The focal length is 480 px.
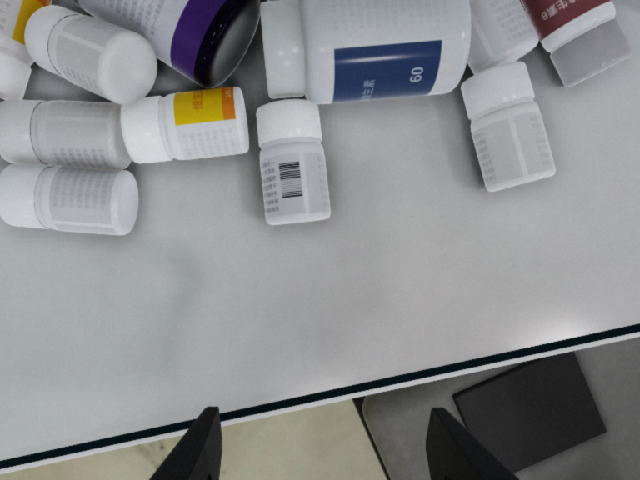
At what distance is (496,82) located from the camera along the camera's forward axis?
21.5 centimetres

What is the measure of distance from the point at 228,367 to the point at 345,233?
88 mm

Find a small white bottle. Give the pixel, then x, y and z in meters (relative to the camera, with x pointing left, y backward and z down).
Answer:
(112, 66), at (0.084, -0.189, -0.070)

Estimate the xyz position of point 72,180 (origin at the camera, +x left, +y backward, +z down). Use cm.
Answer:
(10.8, -20.3, -2.6)

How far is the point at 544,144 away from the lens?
0.22 meters

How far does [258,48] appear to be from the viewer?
23.7 centimetres

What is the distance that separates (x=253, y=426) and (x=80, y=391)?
749mm

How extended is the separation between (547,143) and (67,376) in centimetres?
25.2

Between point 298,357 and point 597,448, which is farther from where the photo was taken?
point 597,448

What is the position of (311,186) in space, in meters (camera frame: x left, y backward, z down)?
(0.004, -0.210, -0.024)

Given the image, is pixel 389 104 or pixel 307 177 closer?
pixel 307 177

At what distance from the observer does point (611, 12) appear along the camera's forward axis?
0.22 metres

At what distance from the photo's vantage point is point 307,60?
196 mm

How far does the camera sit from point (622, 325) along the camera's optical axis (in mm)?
248

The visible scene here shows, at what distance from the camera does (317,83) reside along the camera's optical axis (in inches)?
7.91

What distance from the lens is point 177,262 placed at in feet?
0.77

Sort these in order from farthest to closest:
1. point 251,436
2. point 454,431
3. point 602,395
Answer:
point 251,436, point 602,395, point 454,431

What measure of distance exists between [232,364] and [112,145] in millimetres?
118
